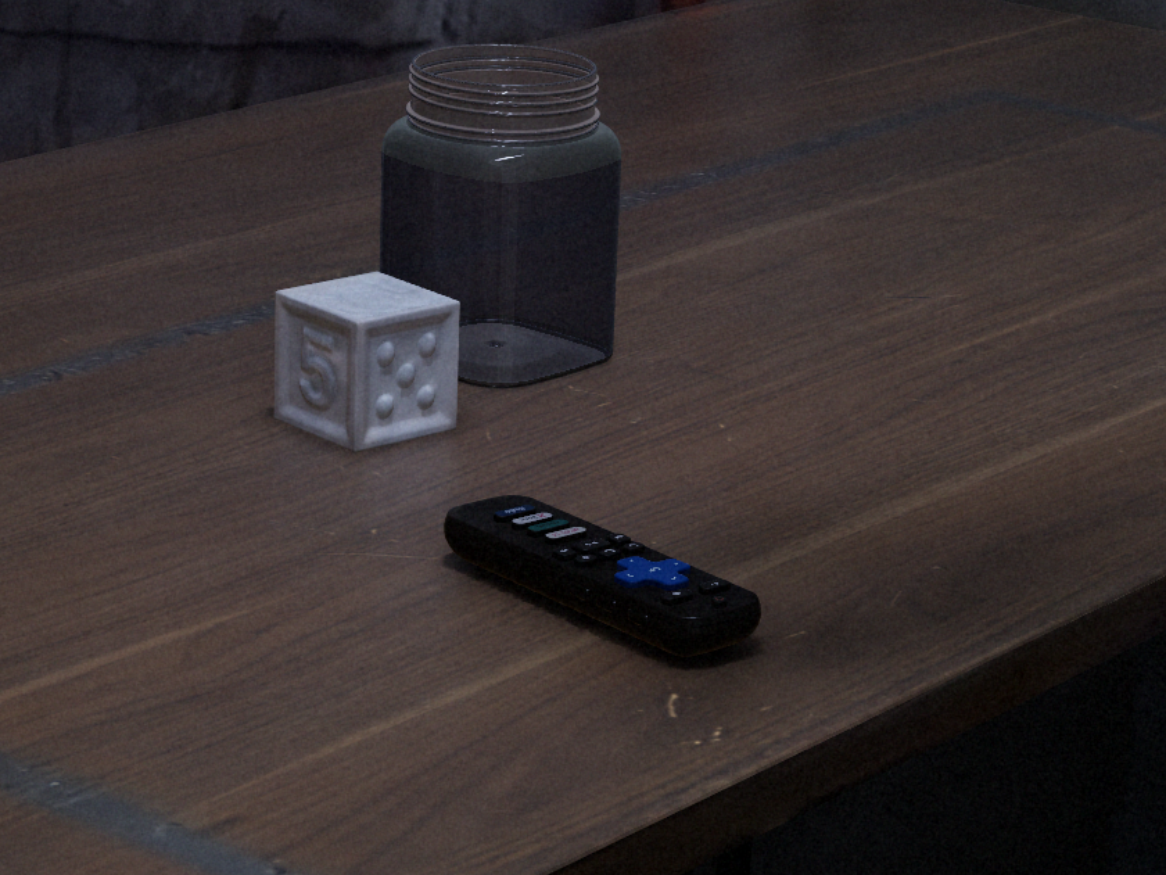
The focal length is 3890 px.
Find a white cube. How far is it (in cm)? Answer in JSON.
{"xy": [397, 334], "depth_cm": 154.0}
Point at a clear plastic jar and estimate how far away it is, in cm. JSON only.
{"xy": [540, 183], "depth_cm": 160.6}
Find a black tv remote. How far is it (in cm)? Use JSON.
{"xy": [534, 531], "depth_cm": 139.7}
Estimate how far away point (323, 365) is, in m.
1.544
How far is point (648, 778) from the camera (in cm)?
124.3
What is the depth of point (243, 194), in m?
1.910
